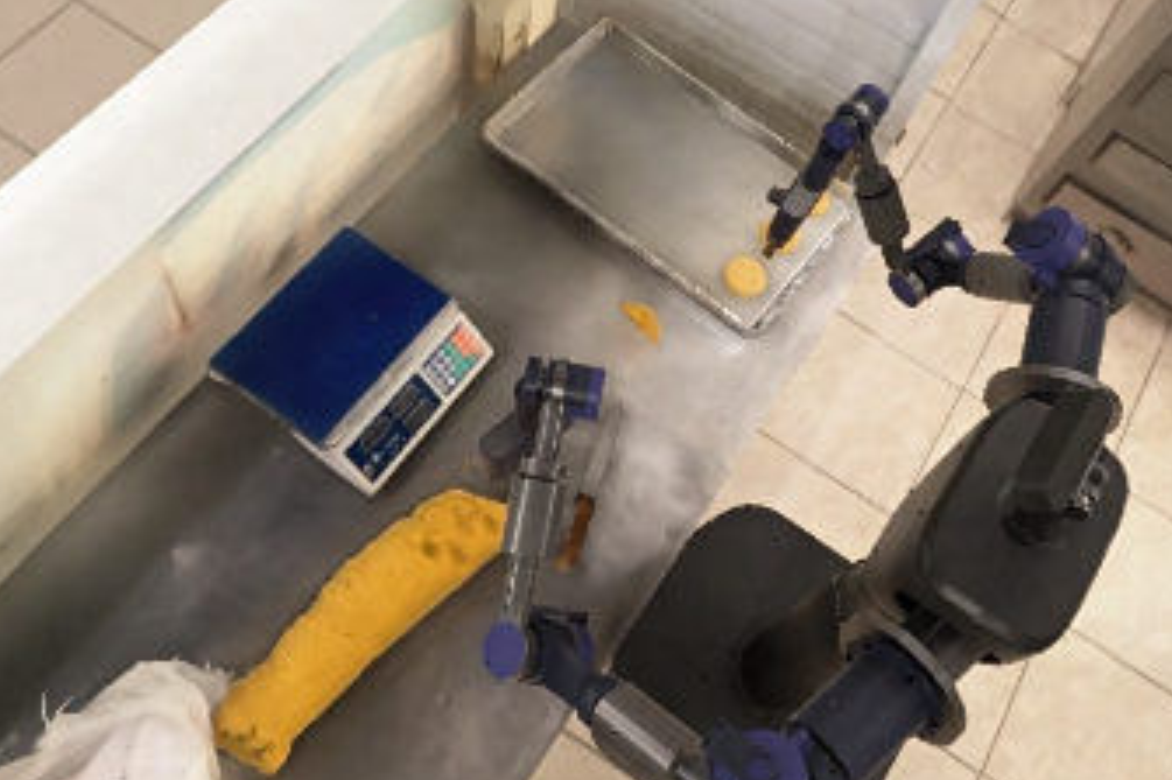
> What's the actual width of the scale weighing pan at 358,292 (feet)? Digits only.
1.1
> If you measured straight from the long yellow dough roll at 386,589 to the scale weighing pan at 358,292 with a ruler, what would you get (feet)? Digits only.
1.6
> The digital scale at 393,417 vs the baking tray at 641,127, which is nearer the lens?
digital scale
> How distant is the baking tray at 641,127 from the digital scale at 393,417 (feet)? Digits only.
2.5
